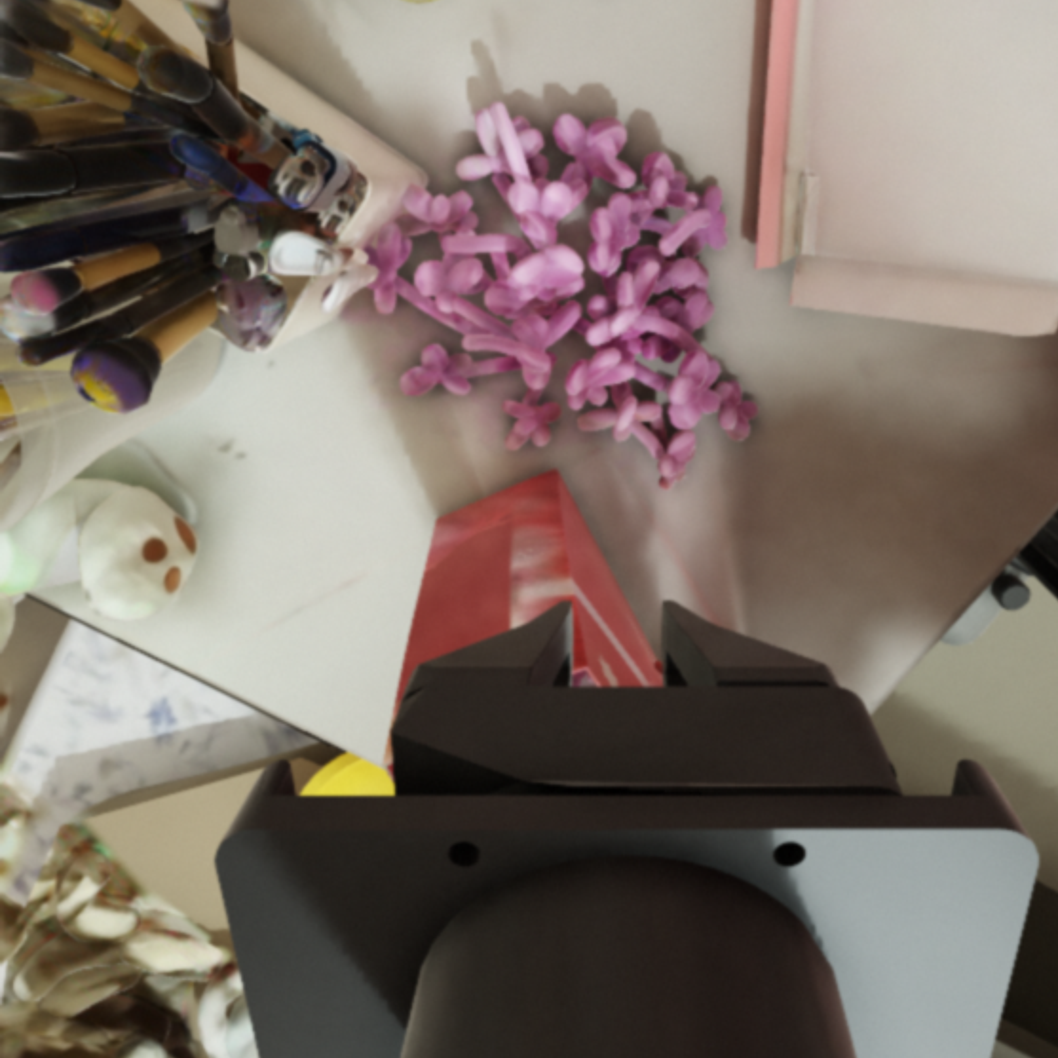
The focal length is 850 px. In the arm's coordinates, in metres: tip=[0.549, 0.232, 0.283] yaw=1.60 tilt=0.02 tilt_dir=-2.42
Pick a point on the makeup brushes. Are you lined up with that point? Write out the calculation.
Makeup brushes: at (130, 270)
Where the gripper would land: (617, 388)
Error right in the image ≈ -0.174 m
Error up in the image ≈ 0.071 m
Image right, in the arm's axes = (cos(yaw), sin(yaw)) = (cos(1.60), sin(1.60)) = (-0.029, 1.000)
Image up, in the arm's axes = (-sin(yaw), cos(yaw)) = (-1.000, -0.029)
Move = error right × image right + error up × image up = -0.174 × (-0.029, 1.000) + 0.071 × (-1.000, -0.029) = (-0.066, -0.176) m
Target = tip + move = (0.549, 0.232) + (-0.066, -0.176) = (0.483, 0.056) m
Length of the move = √((-0.066)² + (-0.176)²) = 0.188 m
Lined up (within 0.02 m)? 0.188 ≥ 0.02, so no
